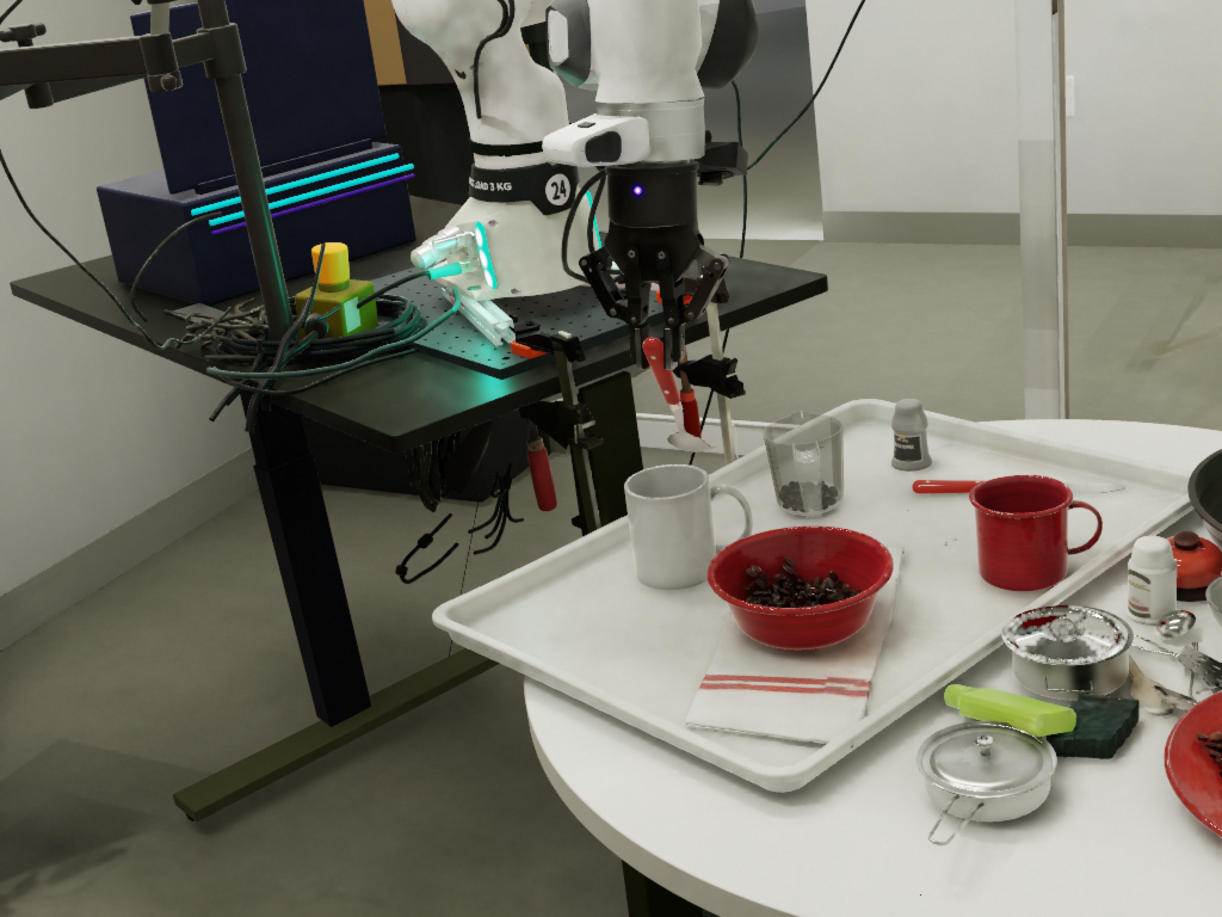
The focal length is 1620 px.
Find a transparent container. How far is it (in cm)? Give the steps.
Position in the image: (807, 462)
Opposite edges: (768, 463), (843, 463)
Apparent size = 843 - 768 = 75 px
Real size ≈ 7.6 cm
Depth = focal length * real size / apparent size = 1620 * 7.6 / 75 = 164.2 cm
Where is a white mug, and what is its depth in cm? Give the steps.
Position in the image: (664, 543)
Opposite edges: (683, 464), (699, 584)
Apparent size = sqrt((699 - 683)^2 + (584 - 464)^2) = 121 px
Real size ≈ 11.9 cm
Depth = focal length * real size / apparent size = 1620 * 11.9 / 121 = 159.3 cm
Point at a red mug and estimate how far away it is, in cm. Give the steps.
Position in the image: (1014, 561)
Opposite edges: (976, 539), (1102, 522)
Apparent size = sqrt((1102 - 976)^2 + (539 - 522)^2) = 127 px
Real size ≈ 11.6 cm
Depth = focal length * real size / apparent size = 1620 * 11.6 / 127 = 148.0 cm
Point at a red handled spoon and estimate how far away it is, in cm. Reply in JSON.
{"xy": [698, 444], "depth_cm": 148.0}
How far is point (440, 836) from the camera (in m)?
2.481
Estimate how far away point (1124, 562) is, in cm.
150.0
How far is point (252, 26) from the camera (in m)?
2.051
